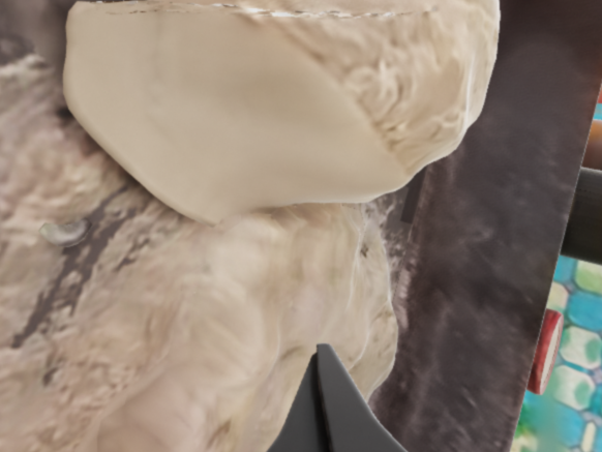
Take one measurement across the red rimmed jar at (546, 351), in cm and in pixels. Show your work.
Actual size ≈ 7.2 cm
Edge pixels: (536, 394), (556, 310)
Size in pixels = √((556 - 536)² + (394 - 310)²) = 86 px
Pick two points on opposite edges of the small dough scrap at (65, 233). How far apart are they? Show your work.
Actual size ≈ 1.8 cm
Edge pixels: (43, 236), (89, 230)
Size in pixels = √((89 - 43)² + (236 - 230)²) = 46 px
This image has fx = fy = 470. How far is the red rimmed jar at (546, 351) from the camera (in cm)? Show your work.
Distance = focal length × actual size / size in pixels = 470 × 7.2 / 86 = 39.3 cm
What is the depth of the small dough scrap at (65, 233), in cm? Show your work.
Distance = focal length × actual size / size in pixels = 470 × 1.8 / 46 = 18.4 cm
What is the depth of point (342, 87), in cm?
19.5
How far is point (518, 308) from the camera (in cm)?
39.9
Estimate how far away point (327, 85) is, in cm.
19.3
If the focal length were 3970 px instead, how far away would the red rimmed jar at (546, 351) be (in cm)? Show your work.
Distance = focal length × actual size / size in pixels = 3970 × 7.2 / 86 = 332.4 cm
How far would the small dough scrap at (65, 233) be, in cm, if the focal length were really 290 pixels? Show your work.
Distance = focal length × actual size / size in pixels = 290 × 1.8 / 46 = 11.3 cm
